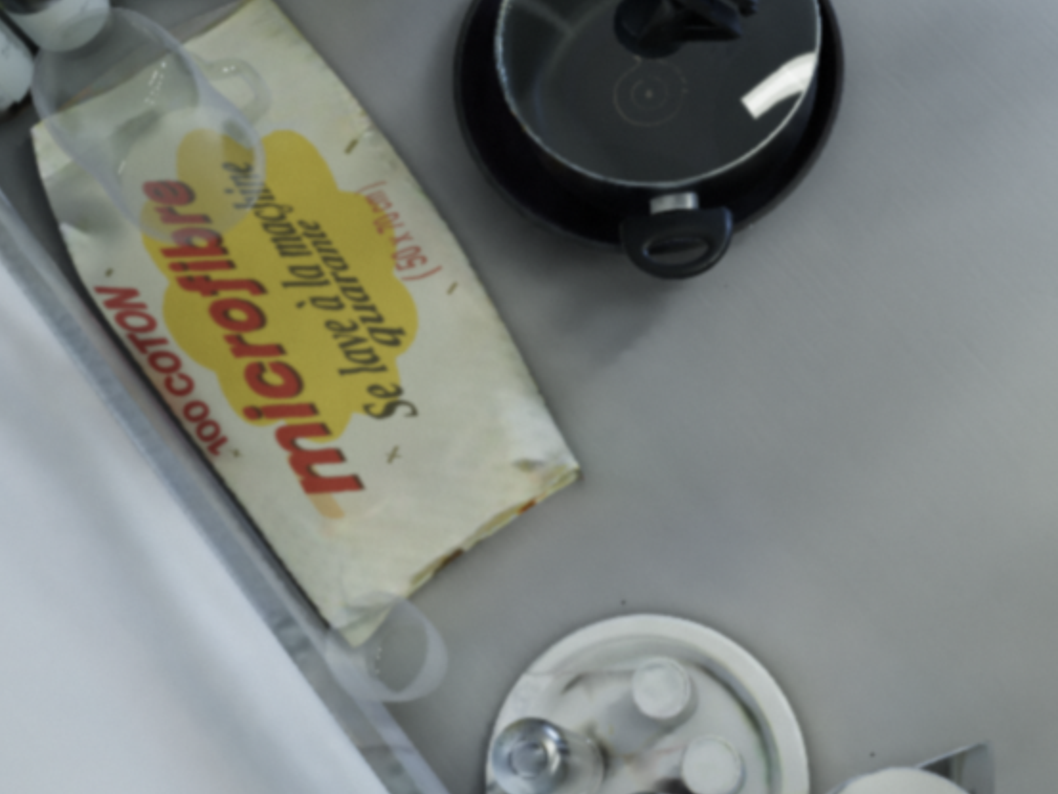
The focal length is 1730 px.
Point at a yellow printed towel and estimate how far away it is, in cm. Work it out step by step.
Position in the image: (305, 395)
Edges: (166, 402), (438, 212)
Size in pixels = sqrt((438 - 166)^2 + (402 - 212)^2) = 332 px
Physical size ≈ 26.5 cm
Depth = focal length * physical size / size in pixels = 1730 * 26.5 / 332 = 138.1 cm
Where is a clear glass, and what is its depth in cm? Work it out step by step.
Position in the image: (395, 657)
Edges: (386, 591), (386, 702)
Size in pixels = 702 - 591 = 111 px
Physical size ≈ 7.6 cm
Depth = focal length * physical size / size in pixels = 1730 * 7.6 / 111 = 118.5 cm
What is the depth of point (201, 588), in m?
1.119
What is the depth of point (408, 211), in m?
1.415
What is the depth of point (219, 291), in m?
1.413
